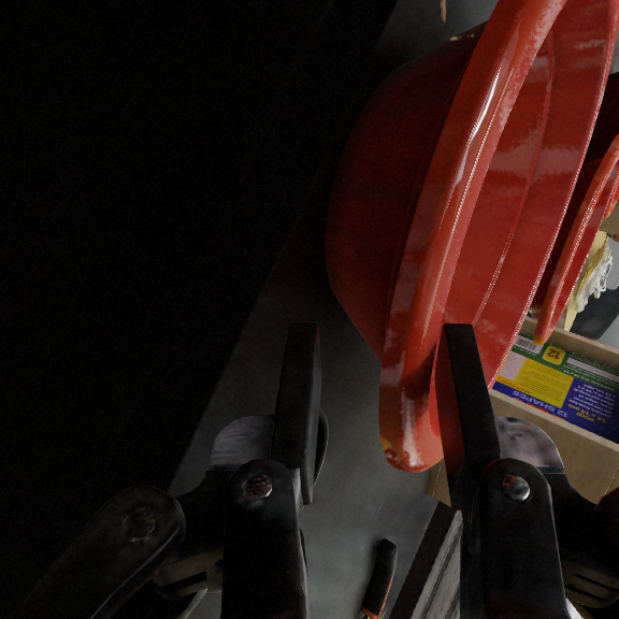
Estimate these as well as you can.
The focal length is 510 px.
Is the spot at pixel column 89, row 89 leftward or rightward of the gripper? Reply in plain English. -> To grasp the spot at pixel column 89, row 89, the jaws have to slide left.
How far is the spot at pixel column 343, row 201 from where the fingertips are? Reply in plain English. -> The spot at pixel column 343, row 201 is located 4.6 centimeters from the end effector's fingertips.
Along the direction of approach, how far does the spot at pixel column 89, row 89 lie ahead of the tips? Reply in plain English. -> The along-axis distance from the fingertips to the spot at pixel column 89, row 89 works out to 10.8 centimeters.
